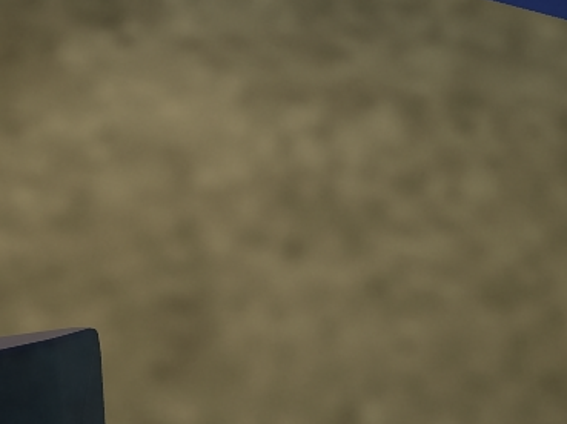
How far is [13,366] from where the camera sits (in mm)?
67

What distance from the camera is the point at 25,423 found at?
70 millimetres

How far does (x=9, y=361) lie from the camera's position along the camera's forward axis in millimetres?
67

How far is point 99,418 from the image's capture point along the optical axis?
94 mm

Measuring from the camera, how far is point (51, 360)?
0.076m

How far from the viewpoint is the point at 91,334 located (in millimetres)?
90

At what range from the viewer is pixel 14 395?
0.222 feet

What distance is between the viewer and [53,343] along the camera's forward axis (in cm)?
7.6
